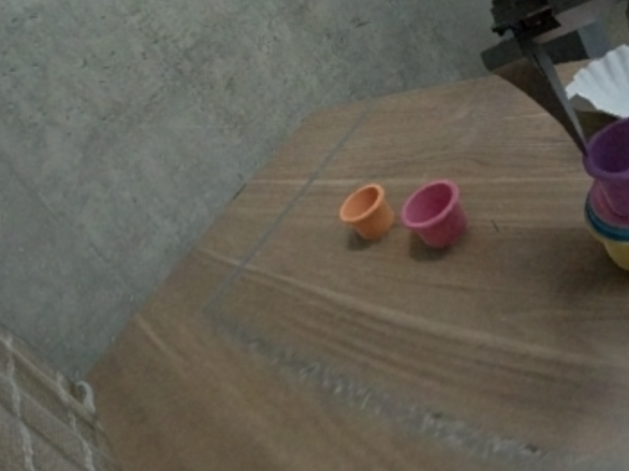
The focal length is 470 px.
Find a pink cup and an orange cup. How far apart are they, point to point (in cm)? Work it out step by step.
Pink cup: at (439, 225), depth ≈ 44.0 cm
Orange cup: at (356, 209), depth ≈ 56.5 cm
Difference in the image plane ≈ 7.4 cm
Depth difference = 56.5 - 44.0 = 12.5 cm
Total distance = √(difference in the image plane² + depth difference²) = √(7.4² + 12.5²) = 14.5 cm
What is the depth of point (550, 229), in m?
0.39
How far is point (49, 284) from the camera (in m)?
0.71
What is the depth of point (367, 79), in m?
1.16
